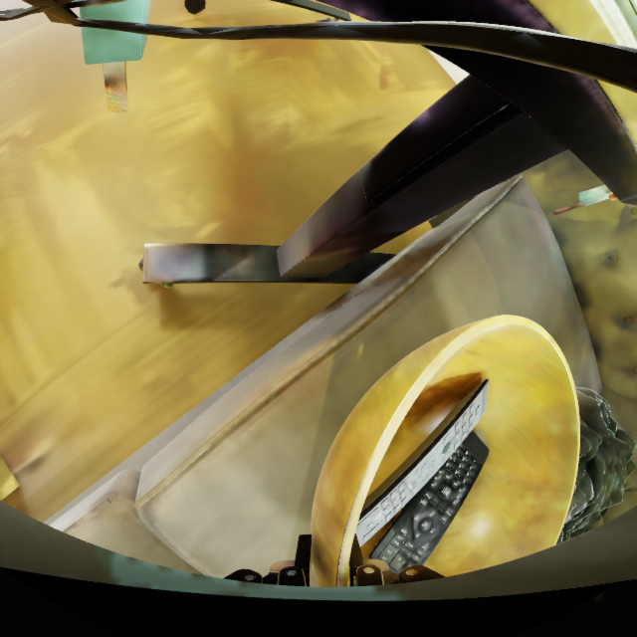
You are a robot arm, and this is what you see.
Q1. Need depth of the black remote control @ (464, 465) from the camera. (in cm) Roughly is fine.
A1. 27 centimeters

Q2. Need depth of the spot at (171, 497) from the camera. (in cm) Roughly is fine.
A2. 24 centimeters

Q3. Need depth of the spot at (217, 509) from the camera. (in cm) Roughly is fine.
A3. 25 centimeters

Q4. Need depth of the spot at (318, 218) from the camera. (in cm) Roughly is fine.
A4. 46 centimeters

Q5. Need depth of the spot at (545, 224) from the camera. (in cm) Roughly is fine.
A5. 52 centimeters

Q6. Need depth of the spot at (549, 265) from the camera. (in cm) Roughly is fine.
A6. 49 centimeters

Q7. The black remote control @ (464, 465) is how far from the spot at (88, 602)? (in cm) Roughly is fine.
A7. 33 centimeters

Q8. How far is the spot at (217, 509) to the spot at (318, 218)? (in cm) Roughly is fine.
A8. 39 centimeters

